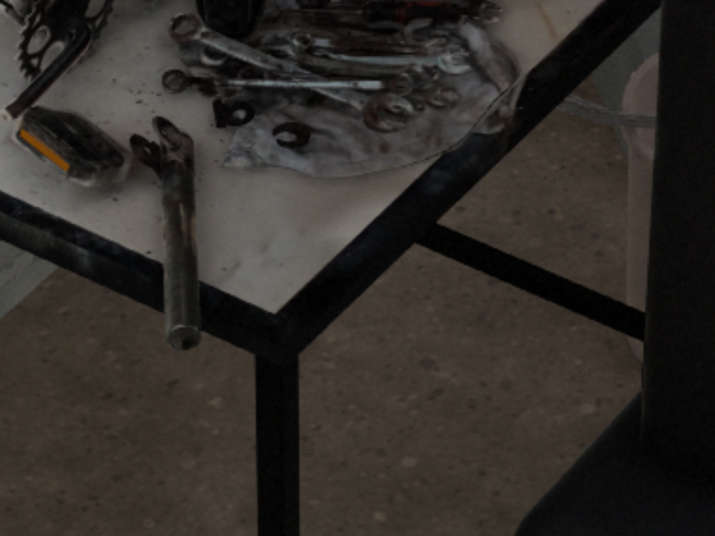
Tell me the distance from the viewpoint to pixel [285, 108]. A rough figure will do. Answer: 4.0 meters
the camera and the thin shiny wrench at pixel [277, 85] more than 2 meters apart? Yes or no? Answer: yes
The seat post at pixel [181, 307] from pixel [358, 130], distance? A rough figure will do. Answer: 0.3 meters
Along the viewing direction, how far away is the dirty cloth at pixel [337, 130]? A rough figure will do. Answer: 4.0 meters
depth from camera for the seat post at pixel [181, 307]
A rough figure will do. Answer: 3.8 meters
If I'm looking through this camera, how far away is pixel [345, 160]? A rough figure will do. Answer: 3.9 meters
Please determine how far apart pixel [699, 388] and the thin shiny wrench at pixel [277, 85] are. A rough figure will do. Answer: 0.5 meters
